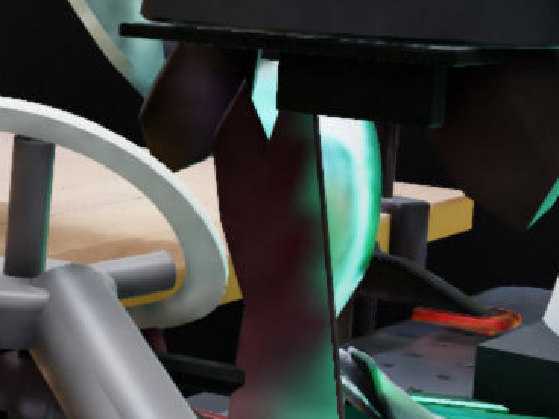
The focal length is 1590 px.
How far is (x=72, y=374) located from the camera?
343mm

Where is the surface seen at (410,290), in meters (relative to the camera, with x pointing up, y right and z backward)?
(-0.037, 0.060, -0.739)

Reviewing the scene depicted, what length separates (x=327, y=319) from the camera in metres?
0.395

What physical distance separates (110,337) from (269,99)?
0.588ft

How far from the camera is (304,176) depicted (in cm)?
41.4

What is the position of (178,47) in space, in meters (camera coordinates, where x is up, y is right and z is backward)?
(0.048, -0.030, -0.466)

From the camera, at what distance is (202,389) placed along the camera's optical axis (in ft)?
1.309

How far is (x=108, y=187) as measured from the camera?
1.093 m

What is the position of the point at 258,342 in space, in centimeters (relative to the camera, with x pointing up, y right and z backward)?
(-3.3, -0.5, -40.1)

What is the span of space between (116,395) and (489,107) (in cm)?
13.9

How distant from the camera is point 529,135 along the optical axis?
41.3 cm

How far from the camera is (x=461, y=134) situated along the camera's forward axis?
423 millimetres

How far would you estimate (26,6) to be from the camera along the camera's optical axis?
1432mm

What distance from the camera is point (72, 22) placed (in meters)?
1.420
